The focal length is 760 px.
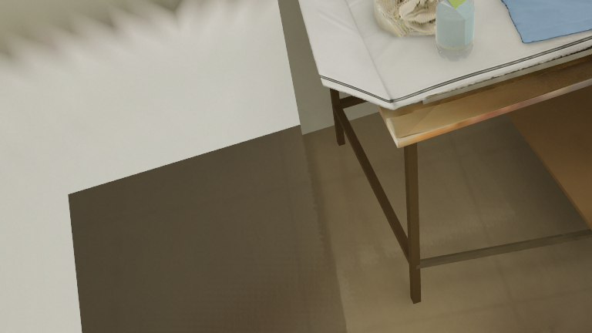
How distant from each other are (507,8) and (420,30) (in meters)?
0.214

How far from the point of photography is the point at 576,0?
68.40 inches

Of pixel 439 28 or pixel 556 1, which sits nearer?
pixel 439 28

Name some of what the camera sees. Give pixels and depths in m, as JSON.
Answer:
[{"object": "clear plastic water bottle", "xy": [452, 29], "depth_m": 1.584}]

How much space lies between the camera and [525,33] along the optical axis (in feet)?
5.524

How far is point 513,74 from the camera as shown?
1.639 m

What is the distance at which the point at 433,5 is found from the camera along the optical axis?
1.740 metres

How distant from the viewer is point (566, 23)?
66.44 inches

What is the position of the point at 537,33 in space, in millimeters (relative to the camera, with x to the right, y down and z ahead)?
(533, -293, 1678)

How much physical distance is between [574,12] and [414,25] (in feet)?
1.174

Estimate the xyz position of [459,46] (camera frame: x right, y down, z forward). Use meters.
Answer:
(0.348, -0.254, 1.615)

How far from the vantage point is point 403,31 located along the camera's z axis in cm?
174.0

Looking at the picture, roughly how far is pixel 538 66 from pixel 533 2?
0.645 feet

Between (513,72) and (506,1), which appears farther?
(506,1)

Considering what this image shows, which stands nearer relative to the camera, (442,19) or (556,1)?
(442,19)

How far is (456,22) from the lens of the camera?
1.569 m

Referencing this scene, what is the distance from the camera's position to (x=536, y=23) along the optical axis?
1.702 m

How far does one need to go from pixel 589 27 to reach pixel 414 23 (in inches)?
14.95
